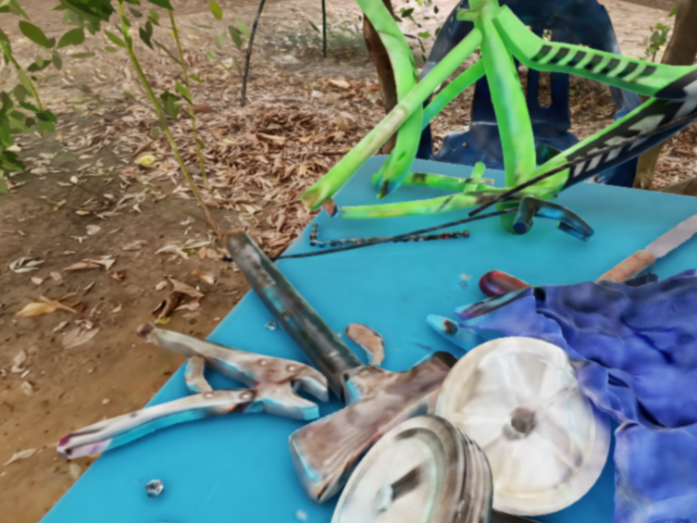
**nearer the camera? the curved brown scrap seen at (x=374, y=349) or the knife seen at (x=653, y=248)**
The curved brown scrap, it seems.

**Of point (x=544, y=176) and the hammer seen at (x=370, y=392), which is a longer way from the camera?**
Point (x=544, y=176) lies farther out.

**Let me check the distance from the rusty pliers seen at (x=266, y=394) to the knife seen at (x=653, y=248).**
About 40.3 cm apart.

**Which one's further back, point (x=687, y=256) or the rusty pliers seen at (x=266, y=394)?**
Looks like point (x=687, y=256).

**Is point (x=520, y=18) located more distant from the camera compared to point (x=509, y=388)? True or false?**
True

**How do point (x=580, y=436) and point (x=205, y=230) compare, which is closer to the camera?**
It looks like point (x=580, y=436) is nearer.

**Compute the depth of point (x=255, y=236) in camera coordinates.**
I'd estimate 186.1 cm.

**Estimate the distance that separates point (x=544, y=176) and the curved brown scrap seen at (x=374, y=349).**
23.0 cm or so.

